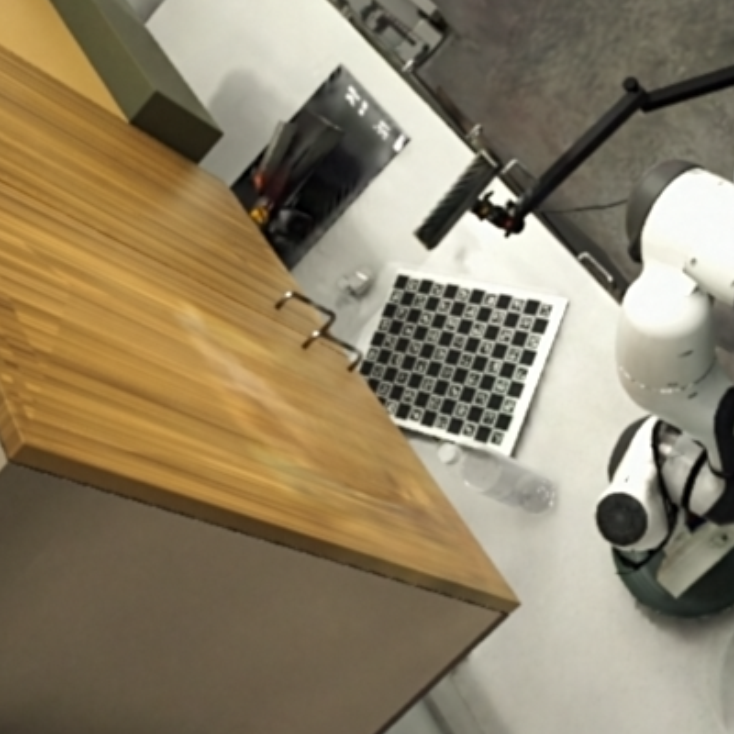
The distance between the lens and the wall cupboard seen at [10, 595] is 1.04 m.
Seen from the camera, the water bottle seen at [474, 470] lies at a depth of 1.90 m.
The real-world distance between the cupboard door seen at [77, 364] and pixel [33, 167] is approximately 0.40 m.
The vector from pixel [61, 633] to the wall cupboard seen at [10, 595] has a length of 0.09 m.
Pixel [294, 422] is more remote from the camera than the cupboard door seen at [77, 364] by 0.30 m.
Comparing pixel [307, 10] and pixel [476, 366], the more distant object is pixel [307, 10].
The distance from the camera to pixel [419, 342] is 2.33 m.
